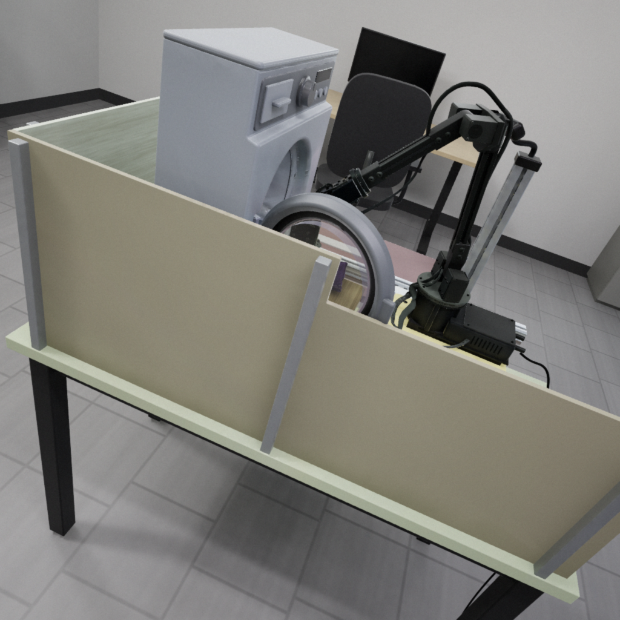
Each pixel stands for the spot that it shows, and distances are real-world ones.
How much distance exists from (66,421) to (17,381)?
2.600 feet

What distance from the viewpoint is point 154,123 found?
3.407 ft

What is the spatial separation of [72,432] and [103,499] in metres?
0.286

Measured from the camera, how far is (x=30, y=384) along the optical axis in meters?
1.745

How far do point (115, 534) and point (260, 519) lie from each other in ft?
1.421

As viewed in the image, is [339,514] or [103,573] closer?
[103,573]

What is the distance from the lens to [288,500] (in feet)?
5.331

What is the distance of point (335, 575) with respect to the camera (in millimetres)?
1461

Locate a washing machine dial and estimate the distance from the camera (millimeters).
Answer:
[304,94], 749 millimeters

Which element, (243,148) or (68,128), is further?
(68,128)

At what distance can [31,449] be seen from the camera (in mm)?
1545

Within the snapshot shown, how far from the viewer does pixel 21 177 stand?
719 millimetres

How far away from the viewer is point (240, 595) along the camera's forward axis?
135.0 cm

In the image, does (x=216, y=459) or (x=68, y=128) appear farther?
(x=216, y=459)

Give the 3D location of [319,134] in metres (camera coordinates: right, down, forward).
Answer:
(0.018, -0.337, 0.920)

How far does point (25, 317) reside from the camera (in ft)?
6.575

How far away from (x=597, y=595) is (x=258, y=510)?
3.886 ft

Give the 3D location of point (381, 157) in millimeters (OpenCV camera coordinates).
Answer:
(382, -817, 2573)

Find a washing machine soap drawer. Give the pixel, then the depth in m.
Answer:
(278, 101), 0.659 m
